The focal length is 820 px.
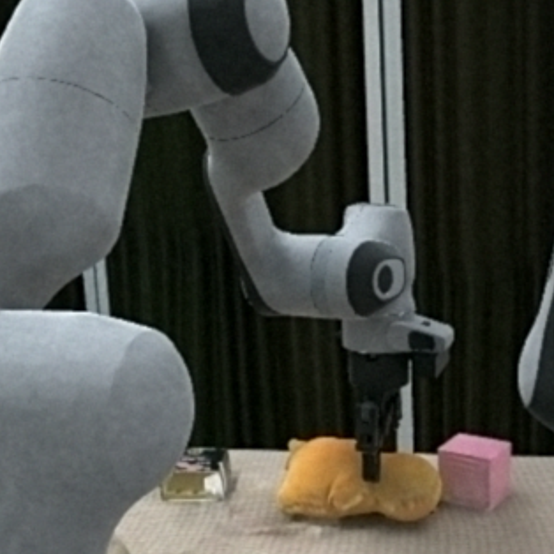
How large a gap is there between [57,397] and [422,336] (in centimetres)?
64.6

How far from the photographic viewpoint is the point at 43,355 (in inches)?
16.82

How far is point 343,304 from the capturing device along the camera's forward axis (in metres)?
0.922

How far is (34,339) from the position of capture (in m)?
0.437

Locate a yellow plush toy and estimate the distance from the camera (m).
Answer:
[415,484], 1.032 m

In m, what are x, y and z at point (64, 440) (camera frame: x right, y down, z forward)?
(-0.111, 0.085, 0.415)

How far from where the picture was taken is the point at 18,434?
0.419 meters

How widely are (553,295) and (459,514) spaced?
1.569 feet

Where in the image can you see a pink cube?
[471, 471]

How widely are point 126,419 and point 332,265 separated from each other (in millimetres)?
530

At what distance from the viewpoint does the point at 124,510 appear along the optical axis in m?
0.460

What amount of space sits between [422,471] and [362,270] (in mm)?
294

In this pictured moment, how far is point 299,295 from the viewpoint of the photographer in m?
0.947

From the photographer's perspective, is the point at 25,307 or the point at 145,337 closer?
the point at 145,337

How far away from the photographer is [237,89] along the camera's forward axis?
2.054 feet

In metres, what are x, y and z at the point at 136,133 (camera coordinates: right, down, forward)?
(-0.097, -0.097, 0.554)

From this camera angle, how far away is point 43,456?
419 millimetres

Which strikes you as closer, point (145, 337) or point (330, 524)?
point (145, 337)
